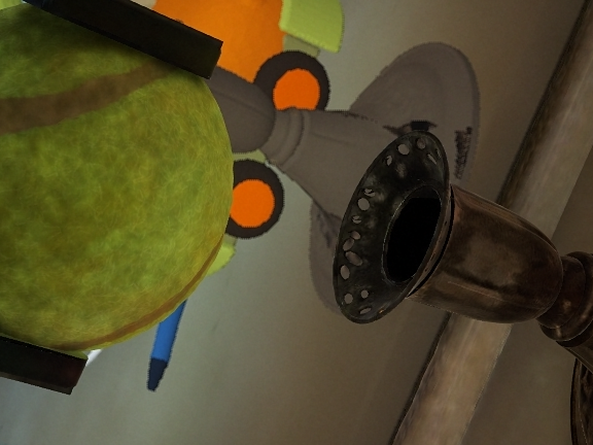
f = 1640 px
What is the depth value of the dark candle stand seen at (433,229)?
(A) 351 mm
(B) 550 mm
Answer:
(A)
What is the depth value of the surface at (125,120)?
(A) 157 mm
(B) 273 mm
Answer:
(B)
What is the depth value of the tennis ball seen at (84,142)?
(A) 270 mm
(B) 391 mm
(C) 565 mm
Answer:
(A)
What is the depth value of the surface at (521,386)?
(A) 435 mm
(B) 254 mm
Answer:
(A)
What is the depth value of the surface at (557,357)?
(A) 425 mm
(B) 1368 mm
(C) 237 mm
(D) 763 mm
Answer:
(A)
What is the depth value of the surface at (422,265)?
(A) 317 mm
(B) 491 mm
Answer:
(A)
